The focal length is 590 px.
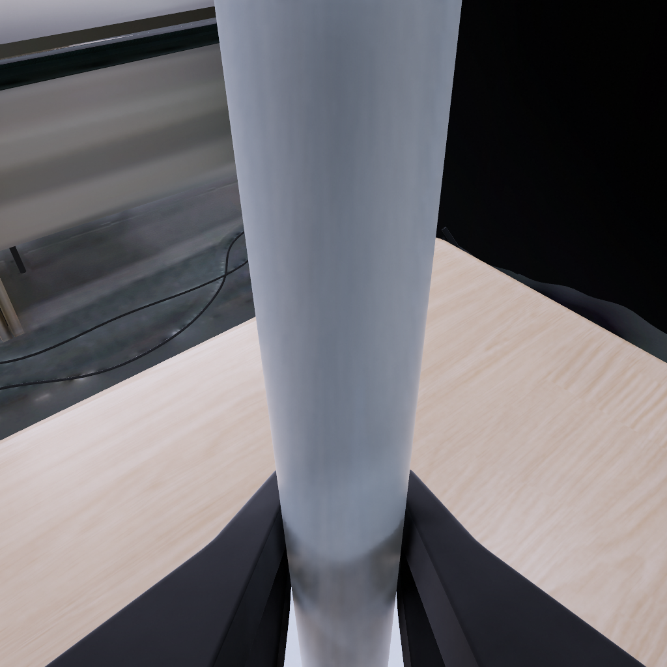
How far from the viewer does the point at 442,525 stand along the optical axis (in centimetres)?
8.3

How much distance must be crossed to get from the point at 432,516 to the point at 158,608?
41 mm

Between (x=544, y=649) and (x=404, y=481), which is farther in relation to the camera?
(x=404, y=481)

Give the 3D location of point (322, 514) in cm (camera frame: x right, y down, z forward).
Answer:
(-0.1, 2.4, 7.8)

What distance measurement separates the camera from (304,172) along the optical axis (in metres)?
0.046

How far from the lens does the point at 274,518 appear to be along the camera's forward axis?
0.283ft

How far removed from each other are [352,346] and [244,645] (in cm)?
3.7

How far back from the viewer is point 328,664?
11.1 centimetres

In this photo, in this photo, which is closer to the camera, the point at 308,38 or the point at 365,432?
the point at 308,38

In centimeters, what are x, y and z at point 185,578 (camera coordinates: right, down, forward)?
(-1.7, 2.9, 6.8)

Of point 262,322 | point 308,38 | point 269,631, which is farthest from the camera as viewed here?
point 269,631

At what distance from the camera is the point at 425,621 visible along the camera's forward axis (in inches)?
3.75

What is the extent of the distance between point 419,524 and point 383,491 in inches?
0.45

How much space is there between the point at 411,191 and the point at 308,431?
0.031 meters

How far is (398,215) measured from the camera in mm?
50

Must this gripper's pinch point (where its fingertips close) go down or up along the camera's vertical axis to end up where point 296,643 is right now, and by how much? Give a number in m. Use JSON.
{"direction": "down", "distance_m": 0.126}

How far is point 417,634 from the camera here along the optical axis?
0.094 meters

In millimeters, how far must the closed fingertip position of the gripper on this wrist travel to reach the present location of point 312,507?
38

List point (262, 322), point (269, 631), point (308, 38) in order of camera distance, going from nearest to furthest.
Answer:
point (308, 38), point (262, 322), point (269, 631)

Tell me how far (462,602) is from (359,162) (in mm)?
47

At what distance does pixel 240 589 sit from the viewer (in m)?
0.066

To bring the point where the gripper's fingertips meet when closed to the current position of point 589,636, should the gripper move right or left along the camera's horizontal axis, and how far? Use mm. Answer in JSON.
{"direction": "right", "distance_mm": 23}

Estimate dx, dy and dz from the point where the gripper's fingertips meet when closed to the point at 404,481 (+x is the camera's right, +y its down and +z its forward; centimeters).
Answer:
(0.8, -1.1, -3.4)

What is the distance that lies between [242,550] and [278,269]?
4.1cm

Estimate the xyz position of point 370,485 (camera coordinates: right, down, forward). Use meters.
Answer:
(0.005, 0.019, 0.074)

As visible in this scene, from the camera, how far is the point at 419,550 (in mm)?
81

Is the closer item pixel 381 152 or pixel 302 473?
pixel 381 152
